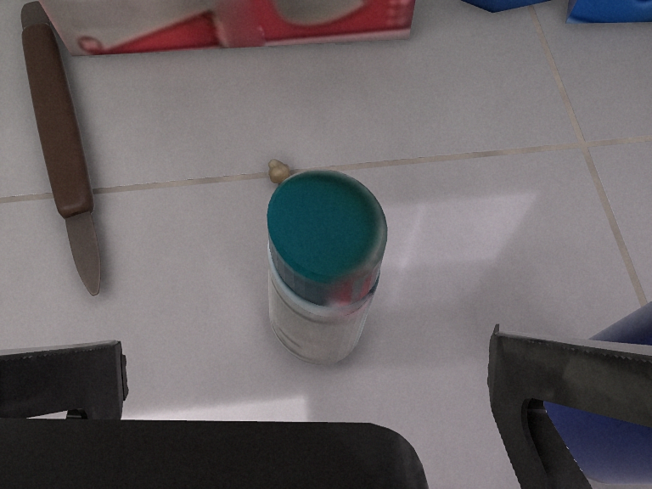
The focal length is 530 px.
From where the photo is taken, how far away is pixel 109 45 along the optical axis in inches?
11.40

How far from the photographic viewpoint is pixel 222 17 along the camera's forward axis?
27.7 cm

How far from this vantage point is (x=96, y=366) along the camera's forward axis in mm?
95

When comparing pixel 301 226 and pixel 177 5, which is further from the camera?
pixel 177 5

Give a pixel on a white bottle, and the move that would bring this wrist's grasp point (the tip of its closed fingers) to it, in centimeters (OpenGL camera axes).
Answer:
[322,349], offset (0.2, -1.4, -8.7)

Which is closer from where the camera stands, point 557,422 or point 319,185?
point 319,185

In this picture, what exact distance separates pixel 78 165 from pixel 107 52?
0.265 ft

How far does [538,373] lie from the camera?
86 millimetres

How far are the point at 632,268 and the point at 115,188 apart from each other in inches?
9.72

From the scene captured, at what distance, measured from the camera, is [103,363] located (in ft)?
0.322

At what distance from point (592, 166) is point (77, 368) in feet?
0.834

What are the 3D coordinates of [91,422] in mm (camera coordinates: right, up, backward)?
(-14, -11, -32)

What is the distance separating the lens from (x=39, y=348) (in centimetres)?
8.4

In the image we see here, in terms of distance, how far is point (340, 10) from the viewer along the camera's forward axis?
0.912ft

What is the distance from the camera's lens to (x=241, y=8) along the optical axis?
10.74 inches

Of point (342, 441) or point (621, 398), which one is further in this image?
point (621, 398)

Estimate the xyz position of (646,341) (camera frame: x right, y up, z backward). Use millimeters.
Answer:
(81, -25, -134)

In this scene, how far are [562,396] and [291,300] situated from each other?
0.102m
